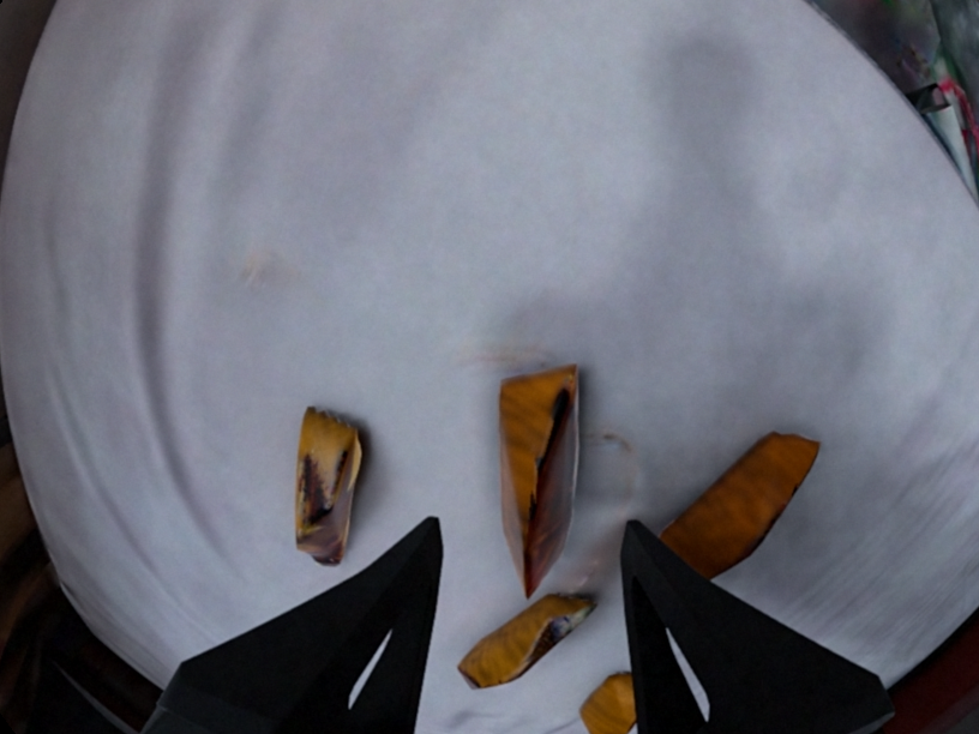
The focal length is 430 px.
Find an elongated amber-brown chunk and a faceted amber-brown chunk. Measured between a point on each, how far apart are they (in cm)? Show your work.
Elongated amber-brown chunk: pixel (547, 512), depth ≈ 12.5 cm
Faceted amber-brown chunk: pixel (610, 707), depth ≈ 18.4 cm
Offset across the image ≈ 15.9 cm
Depth offset = 18.4 − 12.5 = 5.9 cm
Distance = √(offset across the image² + depth offset²) = √(15.9² + 5.9²) = 17.0 cm
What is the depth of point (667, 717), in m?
0.066
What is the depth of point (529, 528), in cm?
11.8
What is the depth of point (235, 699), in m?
0.031
